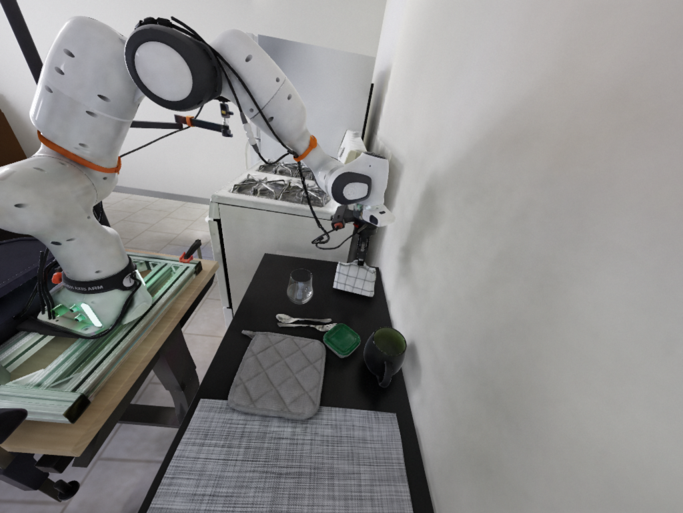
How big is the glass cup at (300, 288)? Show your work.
Actual size ≈ 11.7 cm
Edge pixels: (300, 268), (300, 304)
Apparent size = 304 - 268 = 36 px
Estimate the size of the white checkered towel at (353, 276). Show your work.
Actual size ≈ 14.3 cm
Edge pixels: (336, 272), (375, 281)
Apparent size = √((375 - 336)² + (281 - 272)²) = 40 px
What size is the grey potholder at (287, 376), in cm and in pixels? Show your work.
Actual size ≈ 20.9 cm
Edge pixels: (238, 369), (322, 381)
Apparent size = √((322 - 238)² + (381 - 369)²) = 85 px
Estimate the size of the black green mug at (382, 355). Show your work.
Actual size ≈ 12.4 cm
Edge pixels: (371, 372), (399, 332)
Apparent size = √((399 - 371)² + (372 - 332)²) = 49 px
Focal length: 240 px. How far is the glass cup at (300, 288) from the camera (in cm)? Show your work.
Distance from the camera = focal length · actual size / apparent size = 240 · 11.7 / 36 = 78.0 cm
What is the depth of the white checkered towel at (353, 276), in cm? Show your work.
Distance from the camera = focal length · actual size / apparent size = 240 · 14.3 / 40 = 85.8 cm
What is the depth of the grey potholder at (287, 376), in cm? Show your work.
Distance from the camera = focal length · actual size / apparent size = 240 · 20.9 / 85 = 59.0 cm
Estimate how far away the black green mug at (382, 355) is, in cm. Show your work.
Distance from the camera = focal length · actual size / apparent size = 240 · 12.4 / 49 = 60.7 cm
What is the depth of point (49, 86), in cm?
35.4
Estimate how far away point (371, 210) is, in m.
0.678
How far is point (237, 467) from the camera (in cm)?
44.3
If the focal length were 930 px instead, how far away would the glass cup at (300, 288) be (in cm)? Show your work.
Distance from the camera = focal length · actual size / apparent size = 930 · 11.7 / 36 = 302.2 cm
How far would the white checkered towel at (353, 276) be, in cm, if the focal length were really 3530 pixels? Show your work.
Distance from the camera = focal length · actual size / apparent size = 3530 · 14.3 / 40 = 1262.0 cm
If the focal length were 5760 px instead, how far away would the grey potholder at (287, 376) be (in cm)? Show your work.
Distance from the camera = focal length · actual size / apparent size = 5760 · 20.9 / 85 = 1416.3 cm
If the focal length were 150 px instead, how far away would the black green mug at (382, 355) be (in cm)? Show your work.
Distance from the camera = focal length · actual size / apparent size = 150 · 12.4 / 49 = 38.0 cm
